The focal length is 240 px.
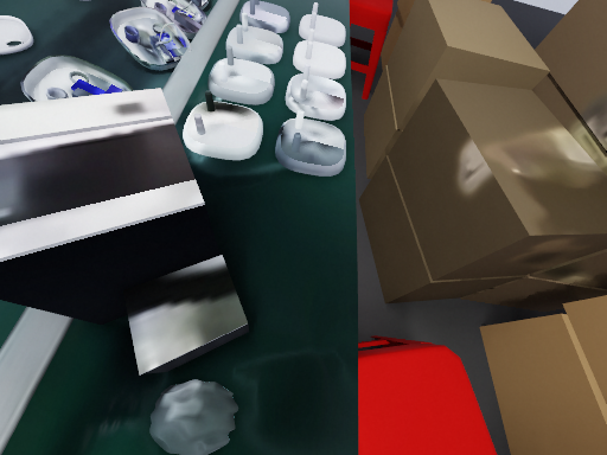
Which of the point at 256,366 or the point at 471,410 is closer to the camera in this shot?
the point at 256,366

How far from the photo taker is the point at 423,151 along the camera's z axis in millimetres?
823

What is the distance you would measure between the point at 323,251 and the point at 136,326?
7.82 inches

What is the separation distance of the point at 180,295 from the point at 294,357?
0.13 metres

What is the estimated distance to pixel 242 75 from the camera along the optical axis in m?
0.43

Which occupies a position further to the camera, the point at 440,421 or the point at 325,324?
the point at 440,421

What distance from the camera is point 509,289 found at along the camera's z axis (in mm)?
974

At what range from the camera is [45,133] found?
0.496 ft

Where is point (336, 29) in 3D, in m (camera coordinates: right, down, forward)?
(0.076, -0.464, 0.572)

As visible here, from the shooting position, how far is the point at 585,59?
0.80m

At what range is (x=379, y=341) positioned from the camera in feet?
2.61

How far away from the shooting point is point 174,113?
0.38 m

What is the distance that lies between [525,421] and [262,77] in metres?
1.33

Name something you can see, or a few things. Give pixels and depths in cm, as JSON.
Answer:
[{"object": "white shell", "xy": [223, 122], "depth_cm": 36.4}, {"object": "black box-shaped machine", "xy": [71, 197], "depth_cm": 13.8}]

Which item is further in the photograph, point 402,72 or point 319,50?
point 402,72

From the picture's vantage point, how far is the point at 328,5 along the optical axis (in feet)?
2.19

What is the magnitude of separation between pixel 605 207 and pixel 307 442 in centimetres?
85.4

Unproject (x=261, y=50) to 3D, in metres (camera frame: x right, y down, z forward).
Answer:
(-0.082, -0.345, 0.476)
